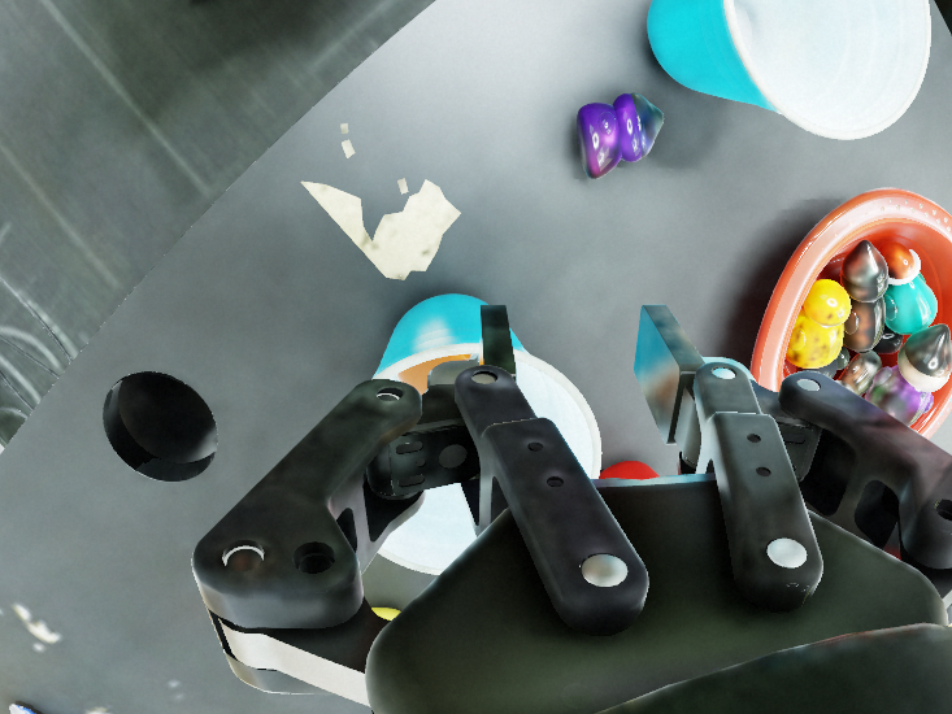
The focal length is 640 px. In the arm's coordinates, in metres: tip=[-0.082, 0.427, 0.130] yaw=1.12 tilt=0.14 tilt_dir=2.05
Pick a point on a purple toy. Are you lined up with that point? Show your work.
Purple toy: pixel (624, 125)
Where the gripper would land: (497, 235)
Offset right in the image: about 0.055 m
Offset up in the image: about 0.057 m
Image right, in the arm's axes = (cos(yaw), sin(yaw)) = (cos(1.12), sin(1.12)) = (0.436, 0.900)
Image up, in the arm's axes = (-sin(yaw), cos(yaw)) = (-0.900, 0.436)
Move = offset right * image right + offset up * image up = 0.055 * (0.436, 0.900) + 0.057 * (-0.900, 0.436) = (-0.027, 0.074) m
Goal = tip + move = (-0.082, 0.427) + (-0.027, 0.074) = (-0.109, 0.501) m
Distance to move = sqrt((-0.027)^2 + 0.074^2) = 0.079 m
Lined up (within 0.02 m)? 0.079 >= 0.02, so no
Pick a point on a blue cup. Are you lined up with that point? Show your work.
Blue cup: pixel (822, 44)
Where the gripper would land: (497, 235)
Offset right in the image: about 0.140 m
Offset up in the image: about 0.101 m
Image right, in the arm's axes = (cos(yaw), sin(yaw)) = (cos(1.12), sin(1.12)) = (0.436, 0.900)
Image up, in the arm's axes = (-sin(yaw), cos(yaw)) = (-0.900, 0.436)
Move = offset right * image right + offset up * image up = 0.140 * (0.436, 0.900) + 0.101 * (-0.900, 0.436) = (-0.030, 0.170) m
Goal = tip + move = (-0.082, 0.427) + (-0.030, 0.170) = (-0.112, 0.597) m
Distance to move = sqrt((-0.030)^2 + 0.170^2) = 0.173 m
Lined up (within 0.02 m)? 0.173 >= 0.02, so no
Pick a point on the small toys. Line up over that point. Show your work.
Small toys: pixel (889, 393)
Where the gripper would land: (497, 235)
Offset right in the image: about 0.227 m
Offset up in the image: about -0.082 m
Image right, in the arm's axes = (cos(yaw), sin(yaw)) = (cos(1.12), sin(1.12)) = (0.436, 0.900)
Image up, in the arm's axes = (-sin(yaw), cos(yaw)) = (-0.900, 0.436)
Move = offset right * image right + offset up * image up = 0.227 * (0.436, 0.900) + (-0.082) * (-0.900, 0.436) = (0.173, 0.169) m
Goal = tip + move = (-0.082, 0.427) + (0.173, 0.169) = (0.091, 0.596) m
Distance to move = sqrt(0.173^2 + 0.169^2) = 0.242 m
Lined up before the move (within 0.02 m)? 0.242 >= 0.02, so no
